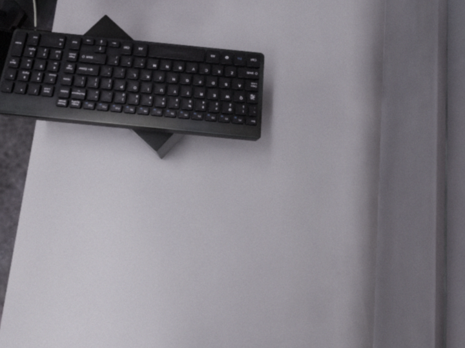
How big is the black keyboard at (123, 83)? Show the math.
True size ≈ 36.2 cm
Edge pixels: (2, 71), (262, 97)
Size in the image = √((262 - 2)² + (97 - 71)²) = 261 px
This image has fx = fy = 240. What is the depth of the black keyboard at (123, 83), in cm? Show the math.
Depth = focal length · true size / size in the image = 240 · 36.2 / 261 = 33.3 cm
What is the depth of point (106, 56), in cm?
34.9
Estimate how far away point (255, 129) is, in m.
0.336
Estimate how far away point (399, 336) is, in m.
0.373
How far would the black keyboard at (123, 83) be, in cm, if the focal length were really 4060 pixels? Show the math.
Depth = focal length · true size / size in the image = 4060 · 36.2 / 261 = 563.1 cm
